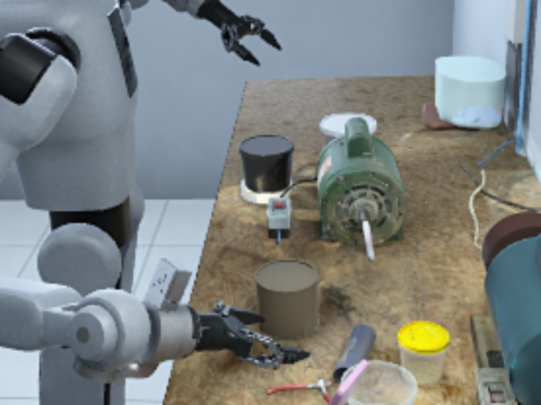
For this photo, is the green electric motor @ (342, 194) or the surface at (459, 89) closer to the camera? The green electric motor @ (342, 194) is the nearer one.
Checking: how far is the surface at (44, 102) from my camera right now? 1.24m or so.
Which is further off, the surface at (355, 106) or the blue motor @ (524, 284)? The surface at (355, 106) is deeper.
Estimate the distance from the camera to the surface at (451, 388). It's 1.41m away.
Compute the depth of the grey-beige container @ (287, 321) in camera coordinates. Roughly 1.52m.
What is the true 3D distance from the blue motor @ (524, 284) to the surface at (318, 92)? About 1.38m apart.
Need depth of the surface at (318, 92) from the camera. I'd say 2.61m.
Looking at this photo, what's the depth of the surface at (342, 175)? I'd estimate 1.72m.
